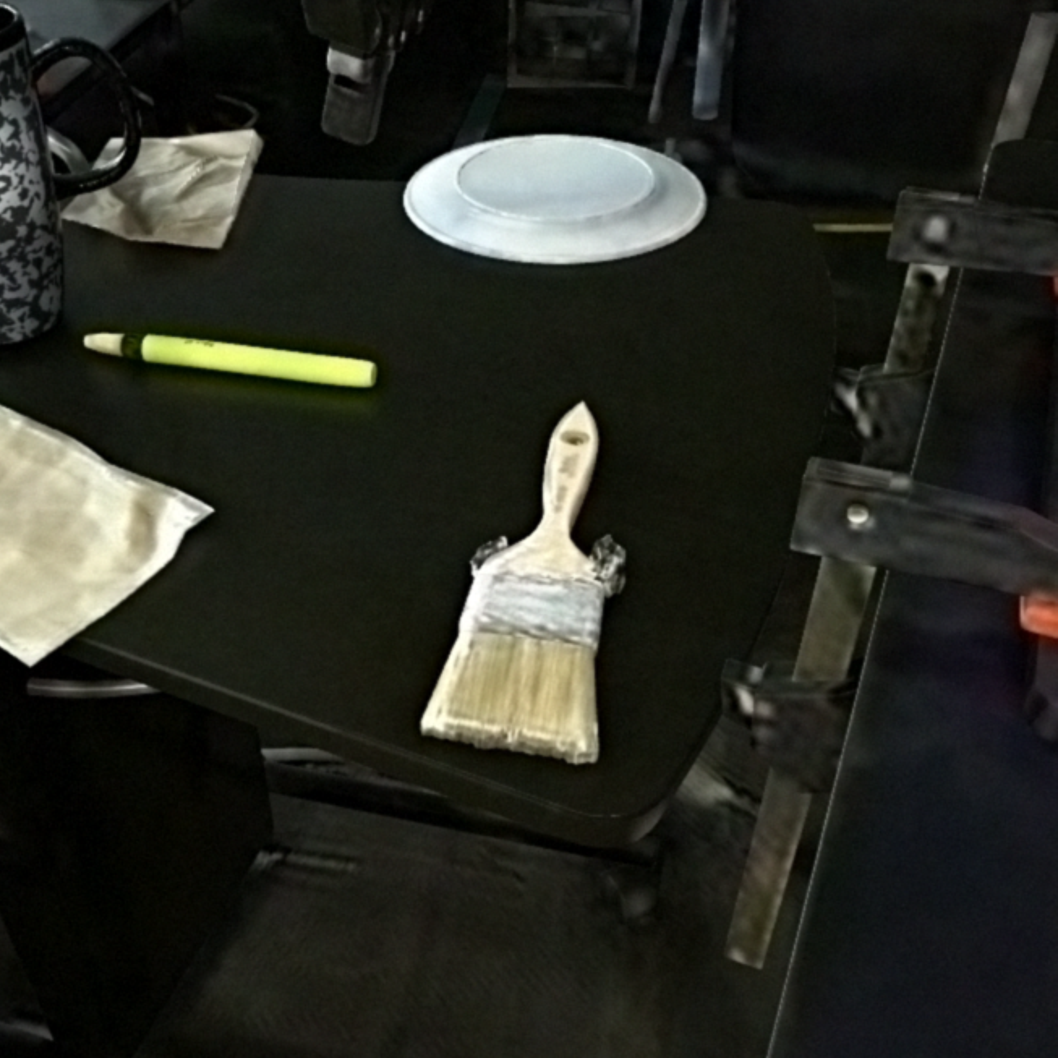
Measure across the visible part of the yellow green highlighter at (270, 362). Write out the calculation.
Actual span ≈ 12.3 cm
Opposite edges: (142, 346), (375, 376)
Apparent span = √((375 − 142)² + (376 − 346)²) = 235 px
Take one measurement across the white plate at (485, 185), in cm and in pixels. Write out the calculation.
Actual span ≈ 19.0 cm
Opposite edges: (403, 199), (706, 199)
Apparent span = 706 − 403 = 303 px
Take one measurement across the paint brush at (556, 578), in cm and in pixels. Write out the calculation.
Actual span ≈ 6.0 cm
Opposite edges: (473, 566), (621, 589)
Apparent span = √((621 − 473)² + (589 − 566)²) = 150 px
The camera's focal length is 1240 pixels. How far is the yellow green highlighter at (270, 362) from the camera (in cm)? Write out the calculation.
Distance = focal length × actual span / apparent span = 1240 × 12.3 / 235 = 64.9 cm
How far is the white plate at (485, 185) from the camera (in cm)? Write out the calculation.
Distance = focal length × actual span / apparent span = 1240 × 19.0 / 303 = 77.8 cm
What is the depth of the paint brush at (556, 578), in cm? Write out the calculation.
Distance = focal length × actual span / apparent span = 1240 × 6.0 / 150 = 49.6 cm
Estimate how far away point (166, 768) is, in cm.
94.8
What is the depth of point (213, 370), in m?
0.638
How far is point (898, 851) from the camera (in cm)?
32.0
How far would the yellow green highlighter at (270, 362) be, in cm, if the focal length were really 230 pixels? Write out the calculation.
Distance = focal length × actual span / apparent span = 230 × 12.3 / 235 = 12.0 cm
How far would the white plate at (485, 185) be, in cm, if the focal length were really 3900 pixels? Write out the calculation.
Distance = focal length × actual span / apparent span = 3900 × 19.0 / 303 = 244.6 cm
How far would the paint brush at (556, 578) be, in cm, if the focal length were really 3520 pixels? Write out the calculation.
Distance = focal length × actual span / apparent span = 3520 × 6.0 / 150 = 140.8 cm
